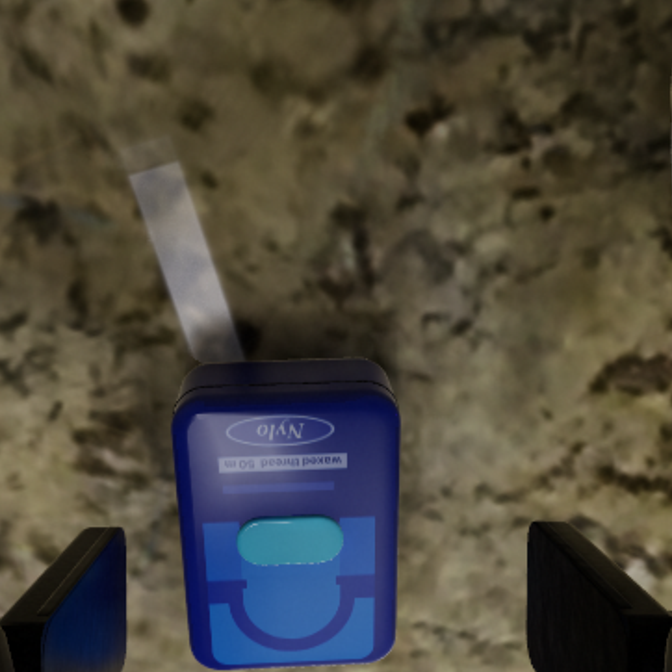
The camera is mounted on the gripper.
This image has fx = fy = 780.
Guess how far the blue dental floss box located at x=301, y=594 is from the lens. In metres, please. 0.14 metres
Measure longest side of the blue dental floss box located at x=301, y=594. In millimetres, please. 57 millimetres
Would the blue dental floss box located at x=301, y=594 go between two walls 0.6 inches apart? no
